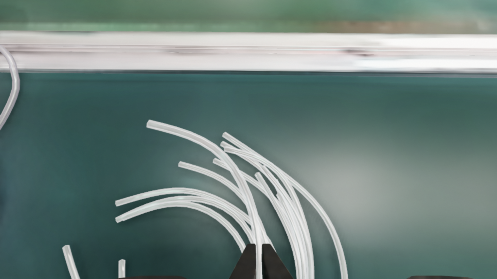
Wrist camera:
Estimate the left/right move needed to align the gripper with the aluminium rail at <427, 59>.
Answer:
15.4cm to the right
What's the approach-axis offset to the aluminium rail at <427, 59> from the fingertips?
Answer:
13.8cm
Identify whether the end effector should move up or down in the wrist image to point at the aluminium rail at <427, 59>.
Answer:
Up
